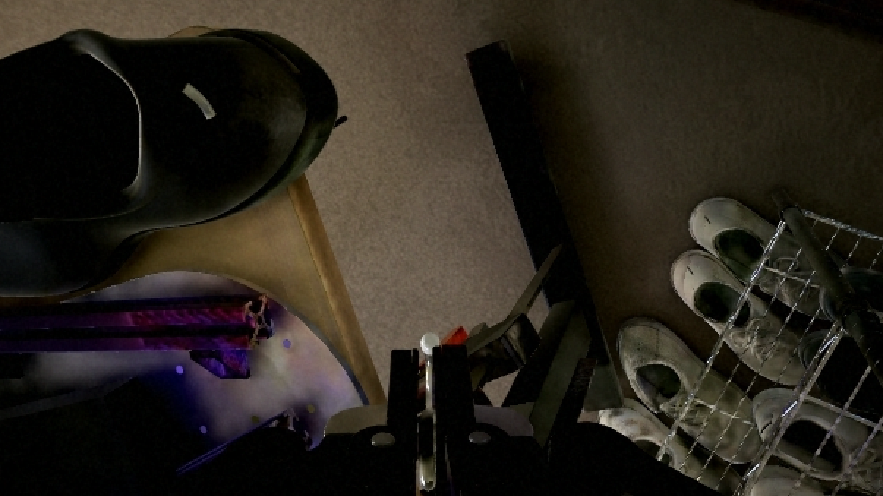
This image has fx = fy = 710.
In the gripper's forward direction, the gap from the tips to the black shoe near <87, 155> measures 22 cm.
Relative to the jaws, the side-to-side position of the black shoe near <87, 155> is 18 cm left.
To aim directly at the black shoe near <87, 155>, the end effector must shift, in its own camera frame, up.
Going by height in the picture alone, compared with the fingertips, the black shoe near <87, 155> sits higher.
